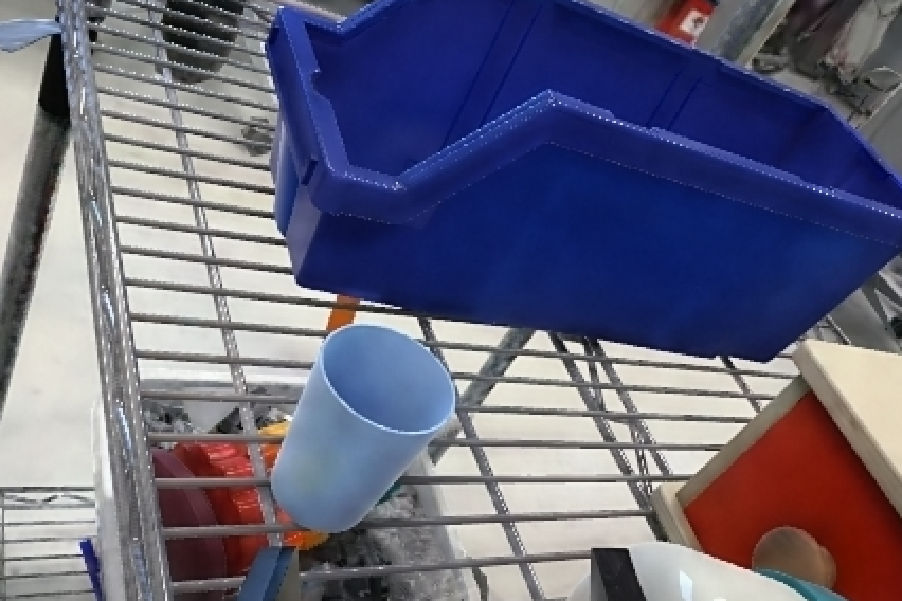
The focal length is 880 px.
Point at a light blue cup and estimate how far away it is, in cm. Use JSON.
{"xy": [350, 468], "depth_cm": 29.0}
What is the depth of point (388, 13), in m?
0.43
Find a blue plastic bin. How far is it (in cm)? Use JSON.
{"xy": [540, 195], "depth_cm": 38.7}
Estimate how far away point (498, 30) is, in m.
0.46
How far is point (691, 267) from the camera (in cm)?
46.0
